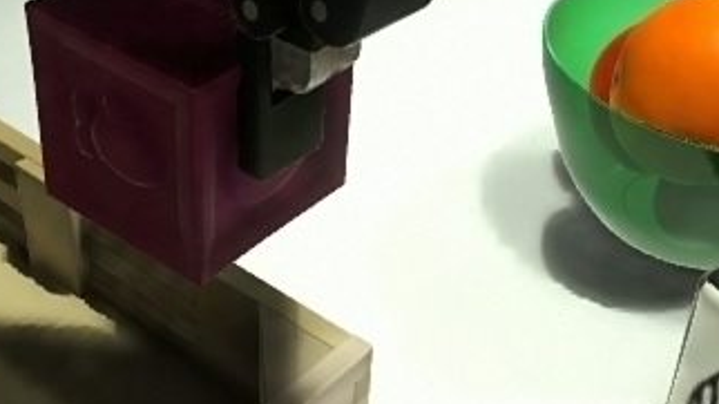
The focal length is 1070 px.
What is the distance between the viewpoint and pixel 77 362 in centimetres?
37.8

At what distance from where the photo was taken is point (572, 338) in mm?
404

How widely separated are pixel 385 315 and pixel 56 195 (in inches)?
6.74

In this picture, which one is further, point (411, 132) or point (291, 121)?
point (411, 132)

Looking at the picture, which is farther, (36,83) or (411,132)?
(411,132)

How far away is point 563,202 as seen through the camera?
472 millimetres

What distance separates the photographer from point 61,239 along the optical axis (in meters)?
0.392

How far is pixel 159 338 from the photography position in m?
0.387

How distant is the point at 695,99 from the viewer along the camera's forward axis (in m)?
0.355

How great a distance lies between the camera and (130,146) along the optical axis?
9.31 inches

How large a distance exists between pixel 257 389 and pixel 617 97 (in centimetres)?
16.3

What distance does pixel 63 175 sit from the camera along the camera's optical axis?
0.264m

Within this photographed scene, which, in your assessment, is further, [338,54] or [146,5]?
[146,5]

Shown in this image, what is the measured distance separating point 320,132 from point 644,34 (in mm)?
173

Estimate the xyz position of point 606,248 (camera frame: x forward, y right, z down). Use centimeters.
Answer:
(44.7, 10.4, 2.0)

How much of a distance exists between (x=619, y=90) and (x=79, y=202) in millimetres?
203

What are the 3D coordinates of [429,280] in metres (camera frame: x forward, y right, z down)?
(0.427, 0.028, 0.031)
